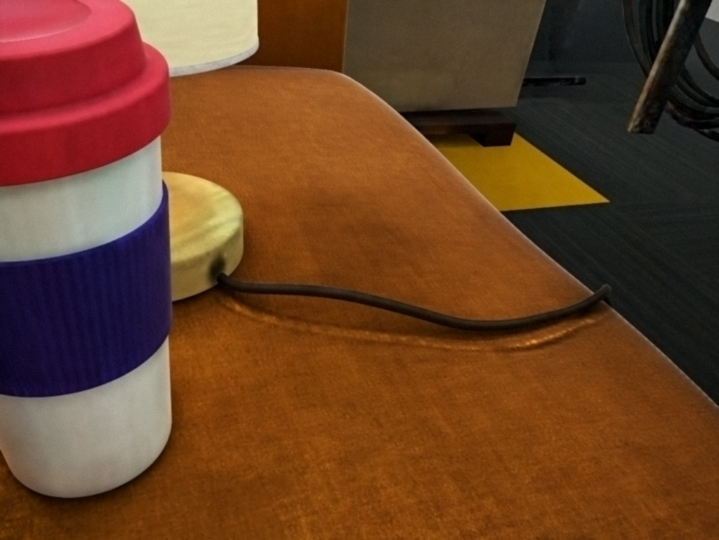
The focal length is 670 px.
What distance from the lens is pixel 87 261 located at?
7.98 inches

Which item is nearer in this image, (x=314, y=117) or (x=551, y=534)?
(x=551, y=534)

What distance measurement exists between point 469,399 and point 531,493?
6.0 centimetres

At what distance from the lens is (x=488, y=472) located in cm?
29.6

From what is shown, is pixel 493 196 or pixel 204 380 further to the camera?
pixel 493 196

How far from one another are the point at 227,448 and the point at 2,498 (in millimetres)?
90

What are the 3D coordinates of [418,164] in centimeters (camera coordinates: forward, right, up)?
(60.7, 5.4, 9.5)

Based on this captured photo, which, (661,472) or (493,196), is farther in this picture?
(493,196)

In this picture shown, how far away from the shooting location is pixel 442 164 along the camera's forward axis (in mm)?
626

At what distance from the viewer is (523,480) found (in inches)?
11.58

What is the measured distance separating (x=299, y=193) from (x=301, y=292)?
0.158m

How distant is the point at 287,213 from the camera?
475 mm

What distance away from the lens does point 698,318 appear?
4.128 ft

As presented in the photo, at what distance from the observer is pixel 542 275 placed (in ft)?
1.527

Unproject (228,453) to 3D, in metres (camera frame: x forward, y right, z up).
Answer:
(0.295, -0.057, -0.080)

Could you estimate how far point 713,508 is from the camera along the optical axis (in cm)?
30.0

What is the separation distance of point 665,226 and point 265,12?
117.1 cm
